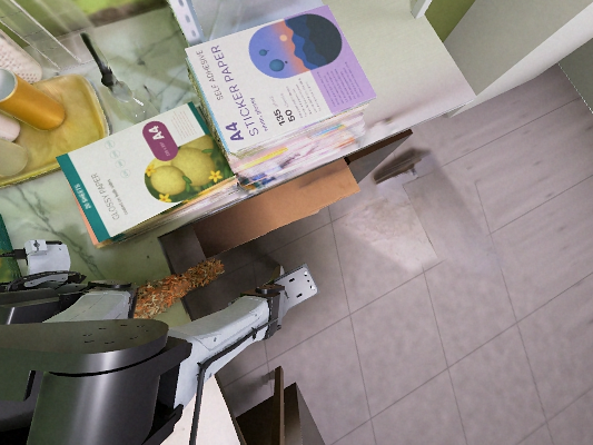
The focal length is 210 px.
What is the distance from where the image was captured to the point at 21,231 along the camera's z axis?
496 mm

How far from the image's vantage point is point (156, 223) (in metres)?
0.49

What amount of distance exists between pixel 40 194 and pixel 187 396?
0.66m

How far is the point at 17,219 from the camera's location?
0.50m

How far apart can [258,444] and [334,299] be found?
79.2 centimetres

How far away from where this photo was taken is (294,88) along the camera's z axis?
407mm

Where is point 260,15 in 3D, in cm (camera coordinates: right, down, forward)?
(-9.2, -54.7, 55.1)

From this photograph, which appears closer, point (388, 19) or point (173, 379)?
point (173, 379)

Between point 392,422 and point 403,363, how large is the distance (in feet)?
1.15

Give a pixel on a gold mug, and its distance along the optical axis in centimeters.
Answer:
(9, 88), 48.2 centimeters

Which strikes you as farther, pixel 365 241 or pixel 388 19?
pixel 365 241

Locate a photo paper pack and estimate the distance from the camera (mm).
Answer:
[137, 161], 483 mm

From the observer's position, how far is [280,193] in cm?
77.8

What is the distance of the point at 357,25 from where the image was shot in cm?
64.2

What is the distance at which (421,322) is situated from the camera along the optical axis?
1.40 meters

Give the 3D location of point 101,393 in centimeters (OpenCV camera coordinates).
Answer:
(-11.1, 9.7, 12.0)

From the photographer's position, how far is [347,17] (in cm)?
64.4

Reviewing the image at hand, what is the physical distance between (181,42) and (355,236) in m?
1.29

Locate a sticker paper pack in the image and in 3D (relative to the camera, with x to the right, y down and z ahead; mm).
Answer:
[312,145], at (37, -173, 467)

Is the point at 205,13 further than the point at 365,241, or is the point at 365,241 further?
the point at 365,241
